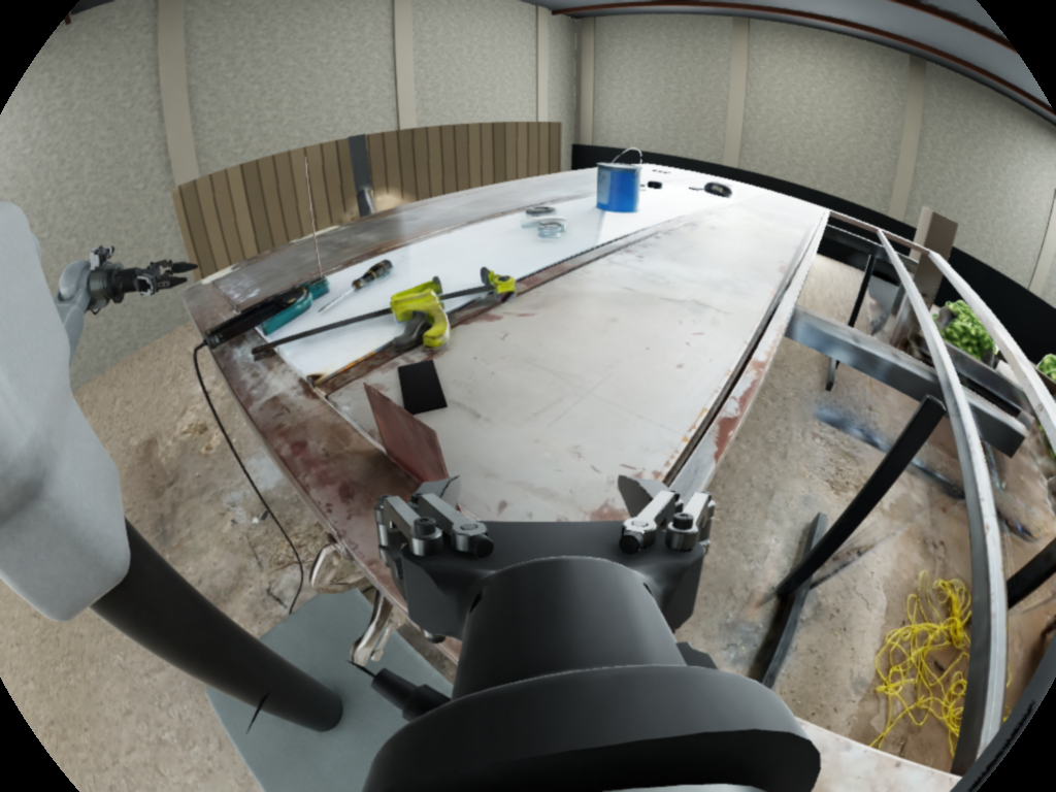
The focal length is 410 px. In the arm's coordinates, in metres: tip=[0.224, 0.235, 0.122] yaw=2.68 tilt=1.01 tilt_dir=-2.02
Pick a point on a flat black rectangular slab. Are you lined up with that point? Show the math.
Flat black rectangular slab: at (425, 387)
Where the gripper would land if lowered straight down: (536, 582)
Offset right in the image ≈ -0.136 m
Offset up in the image ≈ 0.264 m
Image right, in the arm's axes = (cos(yaw), sin(yaw)) = (cos(2.68), sin(2.68)) = (-0.895, 0.445)
Image up, in the arm's axes = (-sin(yaw), cos(yaw)) = (-0.445, -0.895)
Move = offset right * image right + offset up * image up = -0.136 * (-0.895, 0.445) + 0.264 * (-0.445, -0.895) = (0.004, -0.297) m
Target = tip + move = (0.224, 0.235) + (0.004, -0.297) = (0.228, -0.062) m
Length of the move = sqrt(0.004^2 + (-0.297)^2) = 0.297 m
Lined up (within 0.02 m)? 0.297 >= 0.02, so no
